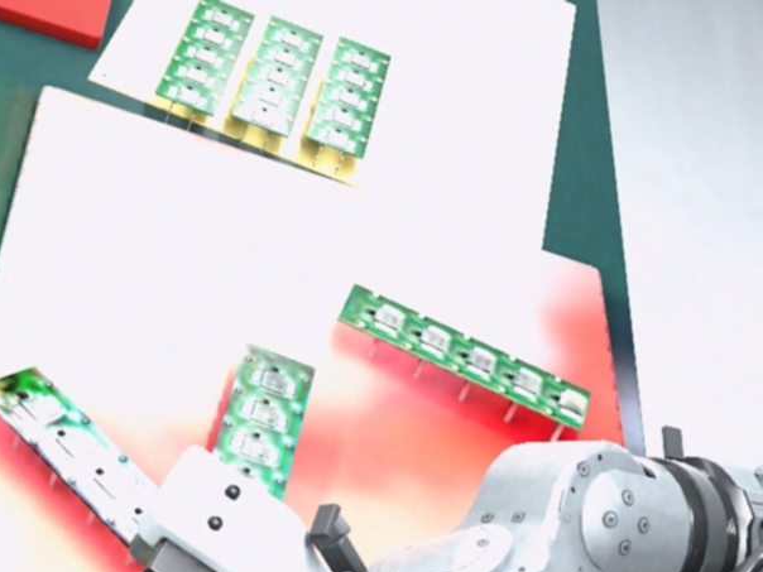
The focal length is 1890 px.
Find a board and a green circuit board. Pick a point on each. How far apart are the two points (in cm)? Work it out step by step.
Board: at (297, 54), depth ~ 133.7 cm
Green circuit board: at (534, 393), depth ~ 109.8 cm
Offset in the image plane ~ 27.2 cm
Depth offset = 133.7 - 109.8 = 23.9 cm
Straight-line distance = sqrt(offset in the image plane**2 + depth offset**2) = sqrt(27.2**2 + 23.9**2) = 36.2 cm
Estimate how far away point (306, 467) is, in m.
1.023
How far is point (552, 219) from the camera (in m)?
1.337
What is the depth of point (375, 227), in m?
1.230
